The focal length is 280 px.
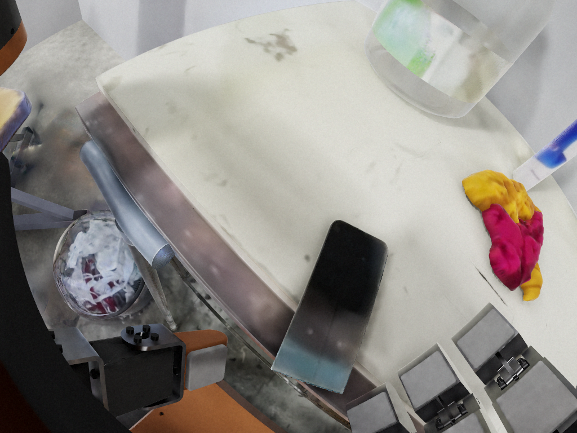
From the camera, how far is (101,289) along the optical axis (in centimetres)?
67.1

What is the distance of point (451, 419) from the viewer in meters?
0.10

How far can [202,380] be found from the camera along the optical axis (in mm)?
115

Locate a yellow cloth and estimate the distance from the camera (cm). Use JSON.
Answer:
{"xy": [511, 195], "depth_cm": 21.6}

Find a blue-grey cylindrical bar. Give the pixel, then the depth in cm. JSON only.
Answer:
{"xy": [142, 232], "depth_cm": 16.9}

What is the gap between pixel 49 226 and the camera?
85.9cm

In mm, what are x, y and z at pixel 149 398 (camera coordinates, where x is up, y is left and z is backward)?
(-80, 61, -92)

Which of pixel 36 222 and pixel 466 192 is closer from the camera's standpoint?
pixel 466 192

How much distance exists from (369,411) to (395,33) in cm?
30.2

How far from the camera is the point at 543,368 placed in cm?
6.5

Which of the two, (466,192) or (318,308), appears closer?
(318,308)

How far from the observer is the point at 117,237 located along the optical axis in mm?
727

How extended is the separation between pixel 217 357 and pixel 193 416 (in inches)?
23.91

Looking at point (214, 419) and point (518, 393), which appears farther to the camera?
point (214, 419)

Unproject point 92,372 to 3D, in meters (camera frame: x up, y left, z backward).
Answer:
(-0.057, 0.072, -0.071)

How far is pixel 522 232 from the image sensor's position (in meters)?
0.20

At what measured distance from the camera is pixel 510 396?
0.07 metres

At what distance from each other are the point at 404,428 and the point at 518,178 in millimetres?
318

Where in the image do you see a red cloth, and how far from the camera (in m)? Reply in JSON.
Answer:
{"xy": [513, 250], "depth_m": 0.184}

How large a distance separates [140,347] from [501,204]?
30.0 cm
